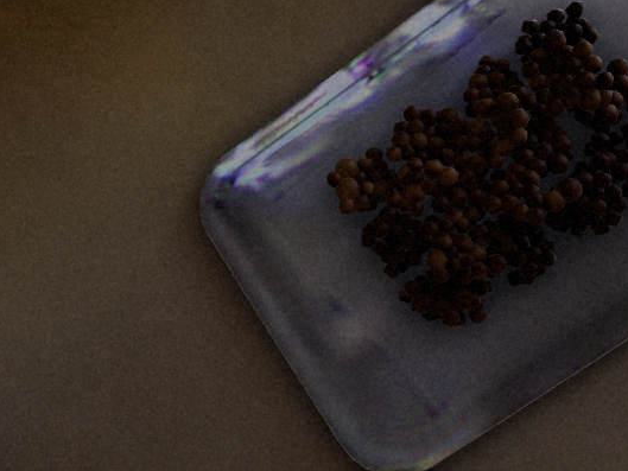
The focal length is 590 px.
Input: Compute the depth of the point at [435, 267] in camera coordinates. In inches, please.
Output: From the viewpoint of this photo, the point at [435, 267] is 8.2 inches away.
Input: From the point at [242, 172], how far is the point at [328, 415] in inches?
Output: Taking depth into account, the point at [242, 172] and the point at [328, 415] are 4.1 inches apart.
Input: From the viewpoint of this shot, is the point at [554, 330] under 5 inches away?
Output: No.
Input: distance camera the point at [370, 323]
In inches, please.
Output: The point at [370, 323] lies at roughly 8.9 inches from the camera.
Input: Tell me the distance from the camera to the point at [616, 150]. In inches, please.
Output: The estimated depth of the point at [616, 150] from the camera is 8.6 inches.
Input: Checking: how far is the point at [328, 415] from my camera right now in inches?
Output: The camera's distance to the point at [328, 415] comes out to 8.6 inches.
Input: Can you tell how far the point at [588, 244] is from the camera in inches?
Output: The point at [588, 244] sits 8.4 inches from the camera.
